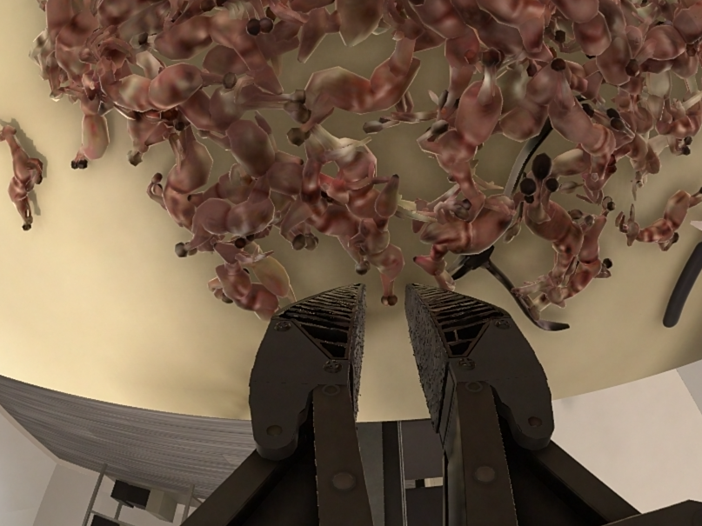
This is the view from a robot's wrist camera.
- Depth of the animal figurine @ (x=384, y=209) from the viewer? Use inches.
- 4.6 in, roughly.
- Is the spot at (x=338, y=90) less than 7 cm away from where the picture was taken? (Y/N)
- N.
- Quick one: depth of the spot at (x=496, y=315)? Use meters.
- It's 0.109 m away.
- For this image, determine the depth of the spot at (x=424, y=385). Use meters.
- Somewhere near 0.113 m.
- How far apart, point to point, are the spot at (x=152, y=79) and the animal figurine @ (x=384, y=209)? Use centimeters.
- Straight line: 8.7 cm.
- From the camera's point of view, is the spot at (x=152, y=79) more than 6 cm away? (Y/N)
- Y.
